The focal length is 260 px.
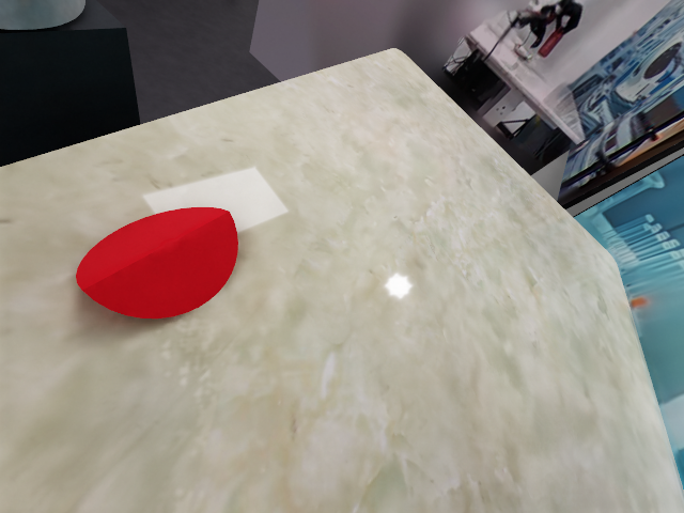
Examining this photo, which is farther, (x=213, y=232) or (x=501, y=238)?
(x=501, y=238)

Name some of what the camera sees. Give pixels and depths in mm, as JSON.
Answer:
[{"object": "red wedge", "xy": [169, 250], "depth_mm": 149}]

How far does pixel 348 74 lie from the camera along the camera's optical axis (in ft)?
1.305

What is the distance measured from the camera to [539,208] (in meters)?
0.521

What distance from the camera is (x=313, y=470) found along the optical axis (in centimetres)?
15.3

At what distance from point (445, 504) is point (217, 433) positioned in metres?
0.160

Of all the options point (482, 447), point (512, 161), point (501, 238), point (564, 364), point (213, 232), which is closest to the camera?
point (213, 232)

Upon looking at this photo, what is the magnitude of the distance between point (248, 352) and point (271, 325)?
0.022 meters

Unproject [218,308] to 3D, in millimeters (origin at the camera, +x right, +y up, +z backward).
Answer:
(-78, -33, -168)

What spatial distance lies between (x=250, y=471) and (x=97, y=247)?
0.484 feet

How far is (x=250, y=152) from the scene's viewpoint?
0.239 metres

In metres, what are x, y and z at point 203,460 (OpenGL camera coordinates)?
(-0.070, -0.102, -0.133)

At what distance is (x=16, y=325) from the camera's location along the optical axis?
0.124 m

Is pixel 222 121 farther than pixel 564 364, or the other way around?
pixel 564 364

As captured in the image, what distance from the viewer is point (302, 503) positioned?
0.144 meters

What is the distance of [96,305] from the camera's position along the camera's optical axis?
0.141 m

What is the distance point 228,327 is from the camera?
6.52 inches

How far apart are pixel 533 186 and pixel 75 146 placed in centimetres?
71.0
